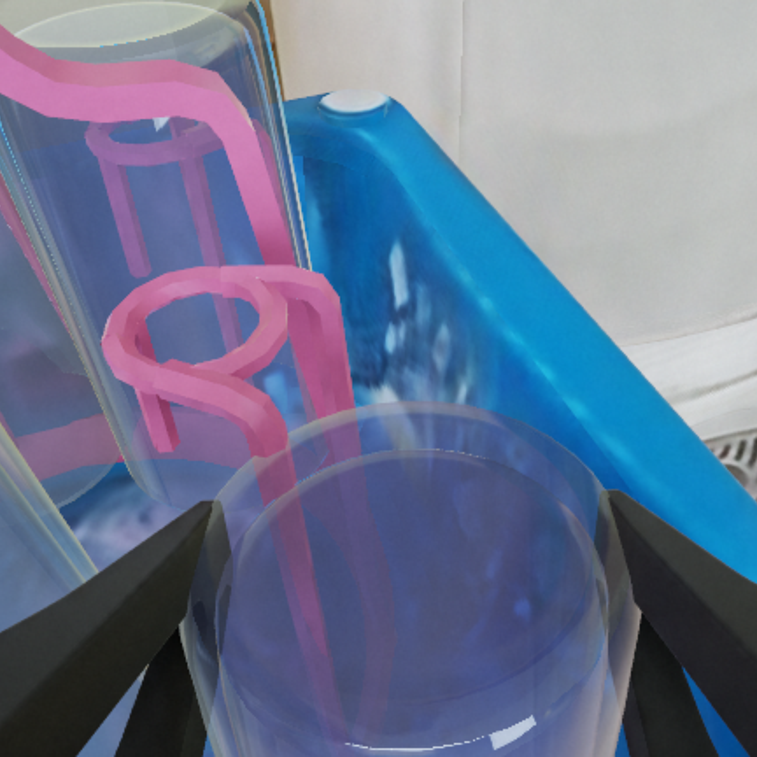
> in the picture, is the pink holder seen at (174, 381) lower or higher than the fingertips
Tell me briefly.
The pink holder seen at (174, 381) is higher in the picture.
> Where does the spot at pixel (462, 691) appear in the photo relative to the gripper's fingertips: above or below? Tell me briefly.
In the photo, the spot at pixel (462, 691) is below the gripper's fingertips.
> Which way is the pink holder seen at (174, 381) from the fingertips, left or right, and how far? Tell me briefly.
3.5 cm left, more or less.
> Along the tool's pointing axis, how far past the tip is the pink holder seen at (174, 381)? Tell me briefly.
0.9 cm ahead.
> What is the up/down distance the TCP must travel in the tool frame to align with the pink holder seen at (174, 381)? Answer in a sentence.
It's 2.1 cm up.
